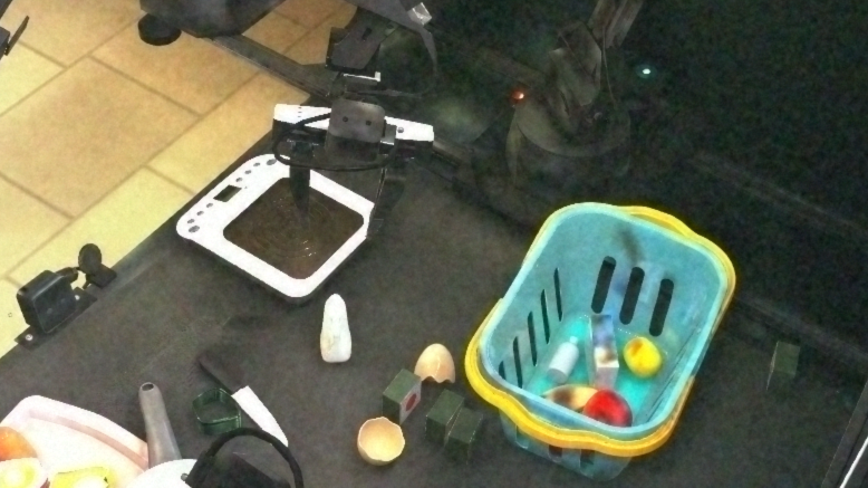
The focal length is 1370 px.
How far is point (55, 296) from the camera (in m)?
1.340
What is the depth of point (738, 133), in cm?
155.7
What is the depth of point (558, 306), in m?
1.417
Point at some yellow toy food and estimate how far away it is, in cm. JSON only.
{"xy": [635, 354], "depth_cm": 133.8}
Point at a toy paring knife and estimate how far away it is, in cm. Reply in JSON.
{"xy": [242, 393], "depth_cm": 131.0}
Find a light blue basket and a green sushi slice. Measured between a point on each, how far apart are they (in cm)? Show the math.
Light blue basket: pixel (701, 307), depth ≈ 131.9 cm
Green sushi slice: pixel (783, 354), depth ≈ 134.1 cm
Gap in the image plane ≈ 9.7 cm
Depth gap = 134.1 - 131.9 = 2.2 cm
Straight-line distance = √(gap in the image plane² + depth gap²) = √(9.7² + 2.2²) = 9.9 cm
